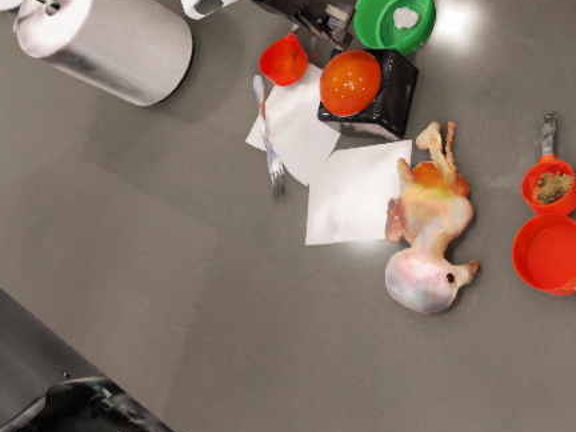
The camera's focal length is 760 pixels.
### How far is pixel (132, 43) beyond the red measuring cup seen at (560, 239) as seen from the camera?
About 0.360m.

### Estimate depth: the toy seen at (424, 270).
About 0.875m.

### For my depth test, please say which of pixel (87, 386) and pixel (554, 198) is the farther object.
Pixel (87, 386).

### distance camera pixel (274, 95)
About 1.174m.

### How far off is the red measuring cup seen at (560, 239) from the toy seen at (424, 270)?
About 0.161m.

### So how far away from us is pixel (186, 48) in this picture?
About 1.286m.

